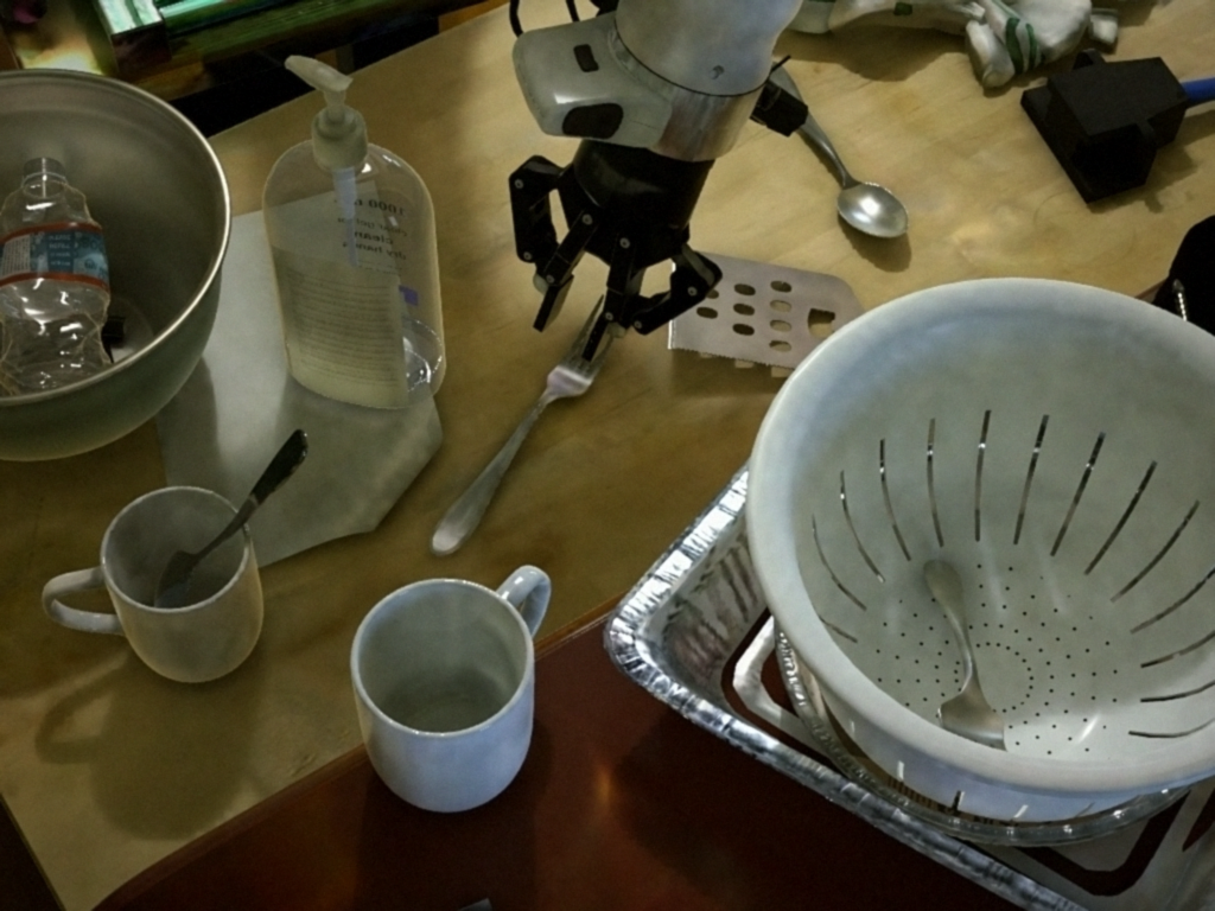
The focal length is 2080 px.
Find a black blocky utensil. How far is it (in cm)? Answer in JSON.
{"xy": [1098, 109], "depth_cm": 142.4}
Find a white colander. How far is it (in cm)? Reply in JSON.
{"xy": [920, 370], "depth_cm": 99.1}
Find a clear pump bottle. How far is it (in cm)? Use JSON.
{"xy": [369, 279], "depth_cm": 120.8}
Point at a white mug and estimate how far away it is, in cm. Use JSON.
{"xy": [439, 644], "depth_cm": 100.6}
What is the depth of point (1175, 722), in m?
0.988
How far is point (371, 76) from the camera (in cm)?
148.8
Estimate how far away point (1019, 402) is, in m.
1.022
